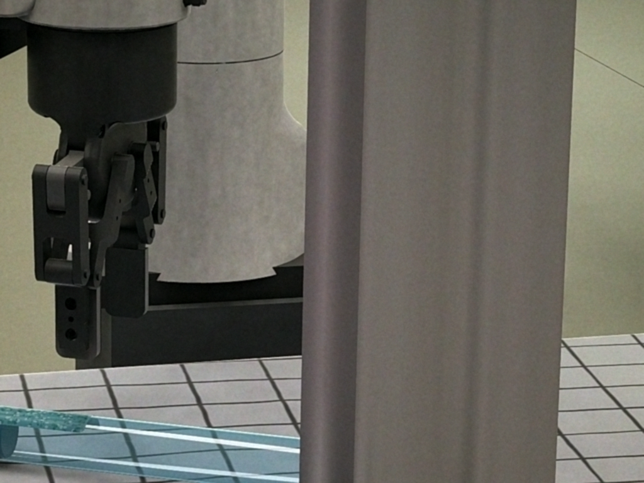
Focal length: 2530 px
<question>Is pixel (254, 231) or is pixel (151, 20) the farther one from the camera?</question>
<answer>Pixel (254, 231).</answer>
<question>Give the range difference of pixel (265, 338) relative to pixel (129, 315).</question>
<answer>0.30 meters.</answer>
<question>how about pixel (302, 178), is it farther than 0.9 meters from the camera</question>
<answer>Yes.</answer>
<question>How much distance separates the camera from pixel (210, 200)?</question>
<answer>1.62 meters.</answer>
<question>Distance from pixel (210, 200) to pixel (151, 20)?</question>
<answer>0.40 meters.</answer>
<question>Where along the depth axis is pixel (229, 48), counting from the camera?</question>
<answer>1.60 meters.</answer>
<question>Pixel (254, 231) is how far from pixel (229, 48)?</question>
<answer>0.12 meters.</answer>
